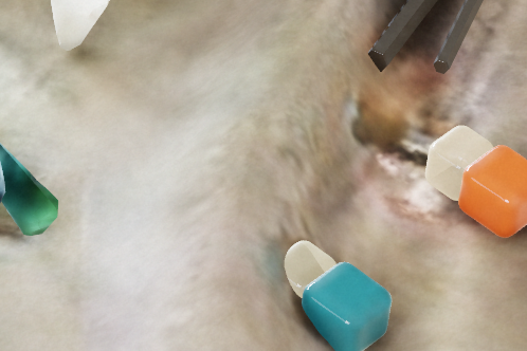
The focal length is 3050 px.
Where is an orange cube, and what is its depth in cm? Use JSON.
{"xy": [495, 202], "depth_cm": 68.7}
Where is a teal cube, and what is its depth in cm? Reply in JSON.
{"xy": [349, 299], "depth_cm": 65.7}
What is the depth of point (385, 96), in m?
0.721
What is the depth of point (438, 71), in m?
0.723
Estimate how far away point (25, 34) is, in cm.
73.5
